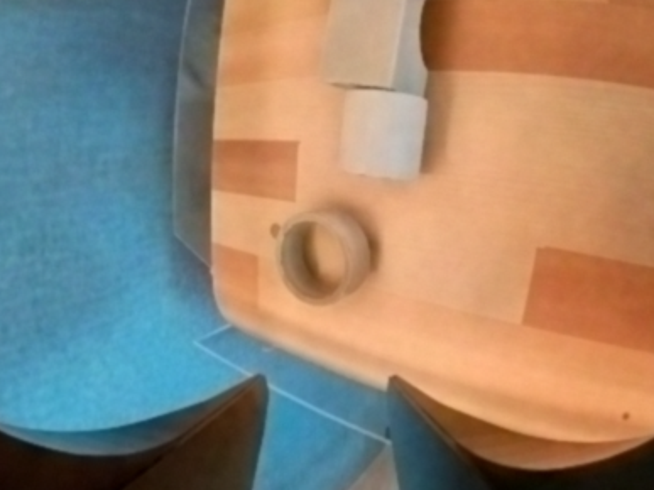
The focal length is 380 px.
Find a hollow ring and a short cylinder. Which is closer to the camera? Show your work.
Hollow ring: pixel (357, 276), depth ~ 15.1 cm
Short cylinder: pixel (396, 139), depth ~ 11.7 cm
Compare the depths: 11.7 < 15.1
Closer to the camera: short cylinder
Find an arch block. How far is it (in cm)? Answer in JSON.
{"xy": [360, 22], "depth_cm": 11.2}
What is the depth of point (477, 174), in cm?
12.8
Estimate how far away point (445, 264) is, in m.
0.140
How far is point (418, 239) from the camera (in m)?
0.145
